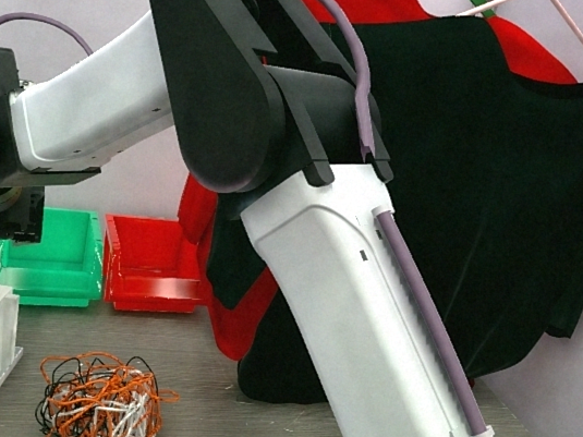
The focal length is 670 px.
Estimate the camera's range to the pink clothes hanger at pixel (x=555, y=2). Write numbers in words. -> five hundred ninety millimetres
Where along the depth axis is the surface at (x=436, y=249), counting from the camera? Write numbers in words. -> six hundred twelve millimetres
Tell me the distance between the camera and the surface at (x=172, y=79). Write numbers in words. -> three hundred thirty-five millimetres
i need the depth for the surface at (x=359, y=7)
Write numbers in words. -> seven hundred seven millimetres
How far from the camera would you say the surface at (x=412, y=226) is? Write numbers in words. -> five hundred ninety-six millimetres
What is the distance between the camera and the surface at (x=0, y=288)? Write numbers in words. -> six hundred fifty-two millimetres
